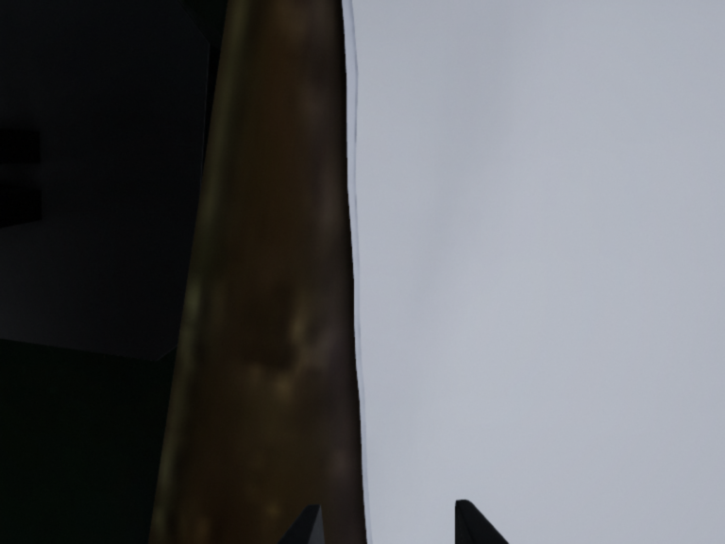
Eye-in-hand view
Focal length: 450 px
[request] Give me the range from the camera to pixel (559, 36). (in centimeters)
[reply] 12.7 cm.
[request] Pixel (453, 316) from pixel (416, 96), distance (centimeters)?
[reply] 6.9 cm.
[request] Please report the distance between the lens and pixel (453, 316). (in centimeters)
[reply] 14.8 cm.
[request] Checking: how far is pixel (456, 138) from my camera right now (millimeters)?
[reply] 134 mm.
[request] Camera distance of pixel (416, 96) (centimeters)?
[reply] 13.1 cm.
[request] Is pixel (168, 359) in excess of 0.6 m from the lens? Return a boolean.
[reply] True
